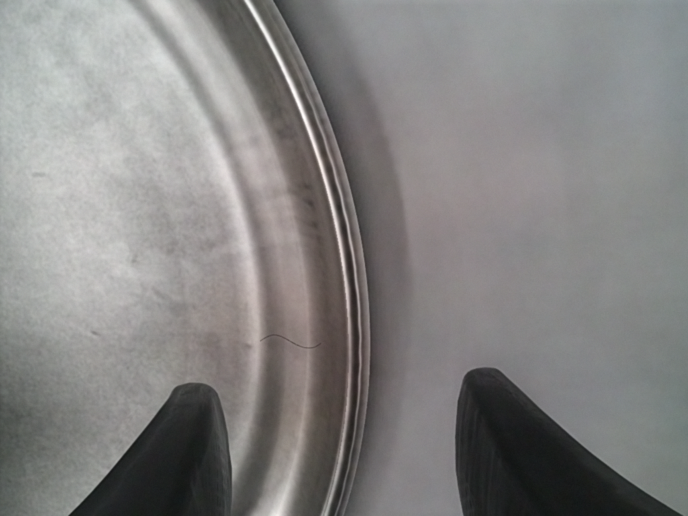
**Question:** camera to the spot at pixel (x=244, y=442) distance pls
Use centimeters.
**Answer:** 18.0

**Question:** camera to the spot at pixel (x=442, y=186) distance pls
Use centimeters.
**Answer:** 16.6

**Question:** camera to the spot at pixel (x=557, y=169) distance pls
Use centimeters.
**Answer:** 16.3

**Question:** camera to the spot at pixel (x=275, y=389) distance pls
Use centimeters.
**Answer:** 17.5

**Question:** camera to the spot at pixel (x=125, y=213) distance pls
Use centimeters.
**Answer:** 17.1

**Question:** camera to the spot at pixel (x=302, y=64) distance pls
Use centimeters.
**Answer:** 14.5

